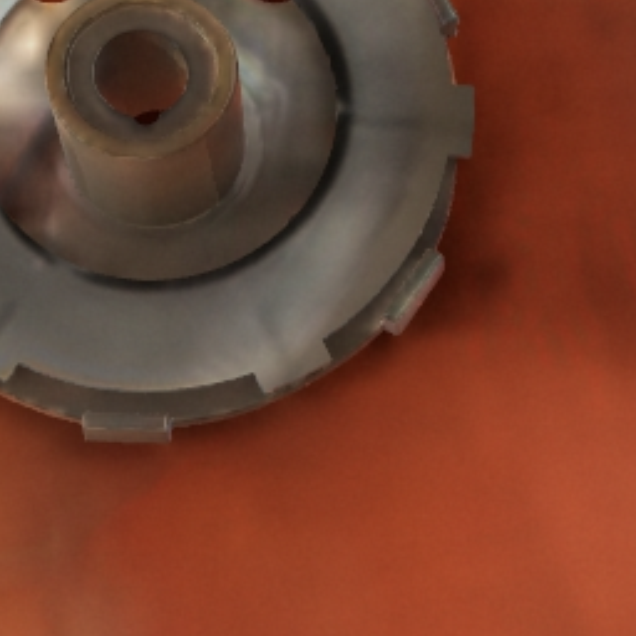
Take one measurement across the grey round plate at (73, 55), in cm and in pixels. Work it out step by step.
Physical size ≈ 5.2 cm
Edges: (3, 208), (307, 18)
Apparent size = √((307 − 3)² + (208 − 18)²) = 358 px
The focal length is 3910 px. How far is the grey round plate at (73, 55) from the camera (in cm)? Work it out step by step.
Depth = focal length × physical size ÷ apparent size = 3910 × 5.2 ÷ 358 = 56.8 cm
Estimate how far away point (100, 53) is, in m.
0.532
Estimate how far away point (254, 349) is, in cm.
54.2
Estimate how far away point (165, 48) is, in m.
0.535
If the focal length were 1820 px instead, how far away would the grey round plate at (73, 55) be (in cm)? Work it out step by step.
Depth = focal length × physical size ÷ apparent size = 1820 × 5.2 ÷ 358 = 26.4 cm
